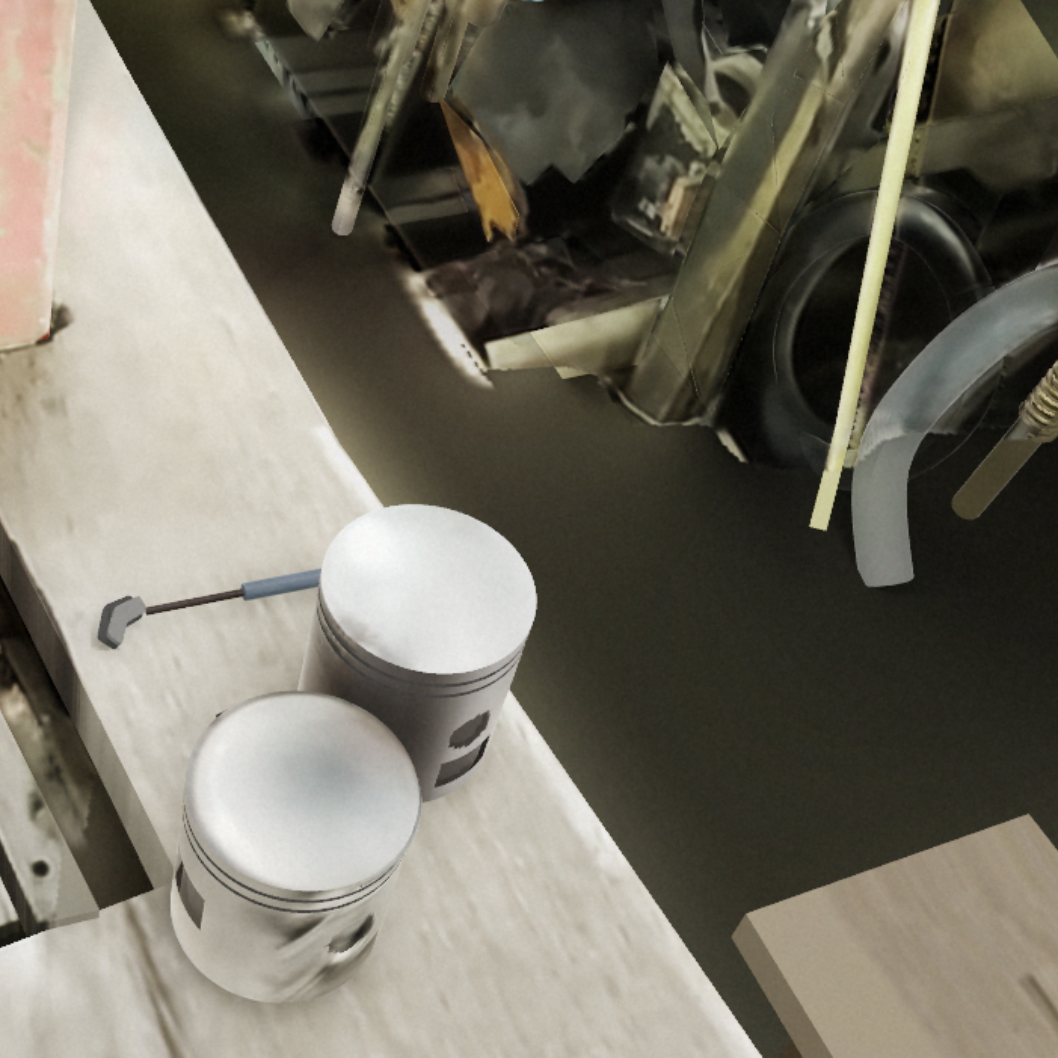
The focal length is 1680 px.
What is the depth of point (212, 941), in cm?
49.4
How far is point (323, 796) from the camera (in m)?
0.473
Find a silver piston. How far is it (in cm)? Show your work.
Pixel: (311, 907)
Edges: (277, 1003), (316, 692)
Size in pixels = √((316 − 277)² + (1003 − 692)²) = 313 px
True size ≈ 9.5 cm
Distance = focal length × true size ÷ size in pixels = 1680 × 9.5 ÷ 313 = 51.0 cm
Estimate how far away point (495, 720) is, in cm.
55.8
